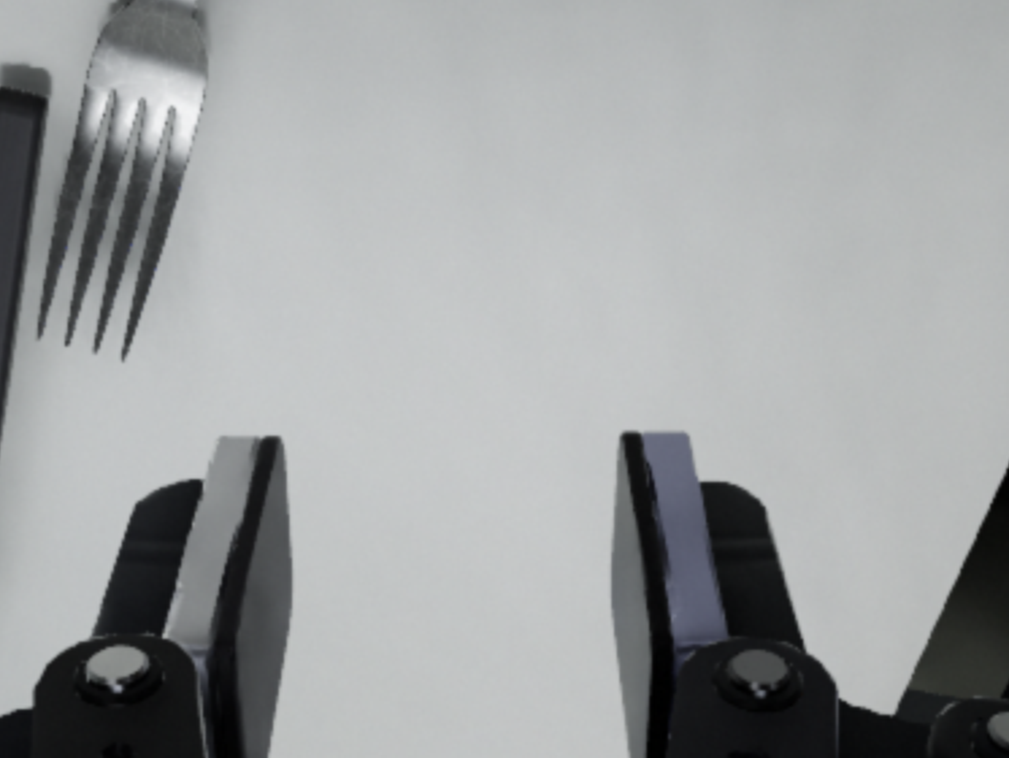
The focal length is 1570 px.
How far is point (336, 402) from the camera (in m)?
0.321
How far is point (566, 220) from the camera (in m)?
0.304
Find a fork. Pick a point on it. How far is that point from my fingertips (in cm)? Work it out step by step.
Where the fingertips would meet: pixel (448, 508), depth ≈ 16.5 cm
Fork: pixel (144, 44), depth ≈ 27.9 cm
Ahead = object depth − fingertip depth = 27.9 − 16.5 = 11.4 cm
Right of the fingertips ≈ -5.6 cm
Down from the fingertips ≈ -7.5 cm
Straight-line distance = √(ahead² + right² + down²) = √(11.4² + (-5.6)² + (-7.5)²) = 14.8 cm
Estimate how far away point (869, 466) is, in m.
0.336
